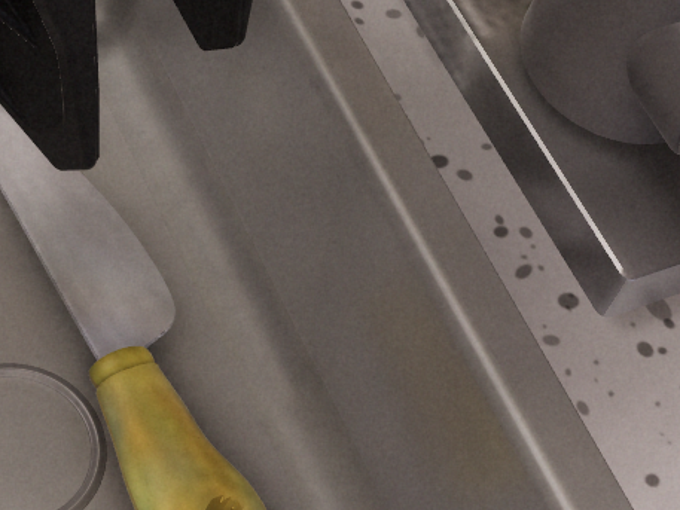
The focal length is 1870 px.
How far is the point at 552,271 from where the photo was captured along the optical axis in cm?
38.1

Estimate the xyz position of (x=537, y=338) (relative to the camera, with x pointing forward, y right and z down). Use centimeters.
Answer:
(37.1, 3.8, 1.6)

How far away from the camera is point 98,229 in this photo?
0.436 metres

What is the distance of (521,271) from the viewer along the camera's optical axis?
1.243 feet

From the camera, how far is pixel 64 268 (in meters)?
0.425

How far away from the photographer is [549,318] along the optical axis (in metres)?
0.375

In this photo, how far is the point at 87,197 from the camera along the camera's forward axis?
0.441 m

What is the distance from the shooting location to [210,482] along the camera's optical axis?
1.302 ft

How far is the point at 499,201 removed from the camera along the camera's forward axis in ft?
1.269

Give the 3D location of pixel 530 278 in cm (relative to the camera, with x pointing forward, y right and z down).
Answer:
(37.9, 3.8, 0.5)
